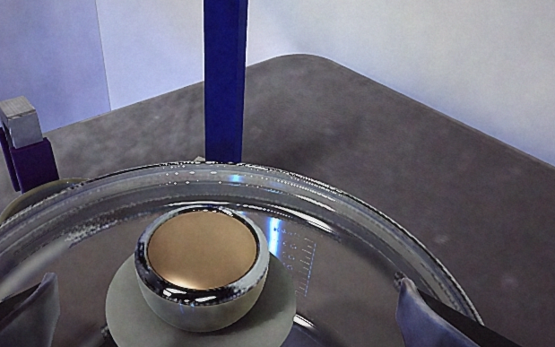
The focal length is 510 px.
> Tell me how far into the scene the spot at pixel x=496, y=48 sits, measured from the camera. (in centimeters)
Roughly 57.4cm.
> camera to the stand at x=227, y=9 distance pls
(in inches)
Roughly 14.6in.
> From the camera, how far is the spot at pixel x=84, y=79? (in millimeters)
Roughly 1329mm.
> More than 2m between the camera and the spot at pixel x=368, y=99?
Nope.
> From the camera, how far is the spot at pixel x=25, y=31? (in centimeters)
Roughly 116.2cm.
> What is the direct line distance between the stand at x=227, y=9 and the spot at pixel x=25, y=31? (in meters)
Roughly 0.985m.
